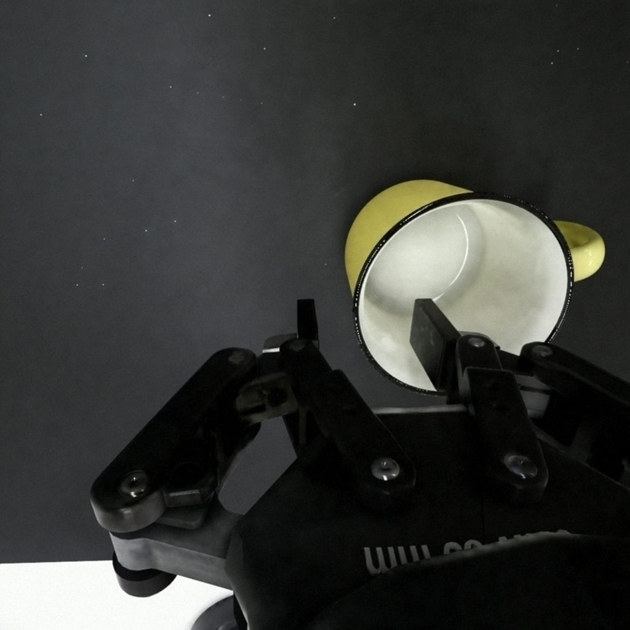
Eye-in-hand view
Q: Is the spot at <621, 309> further left than the gripper is? True or false?
A: false
Q: What advance is still needed to bring the fingertips level with the spot at <334, 363>, in millimeters? Answer in a sentence.
A: I'd say 89 millimetres.
Q: How big a vertical shift, in the tool frame, aims the gripper at the spot at <334, 363>, in millimeters? Tell me briefly.
A: Looks like 79 millimetres down.
Q: You're looking through the wrist camera. How would you move to aim straight at the spot at <528, 175>, in millimeters? Answer in a sentence.
A: That's 110 millimetres right and 47 millimetres up.
Q: What is the depth gap between the gripper fingertips and the spot at <528, 175>, along the approach direction only, in millimeters? Tell me briefly.
A: Something like 88 millimetres.
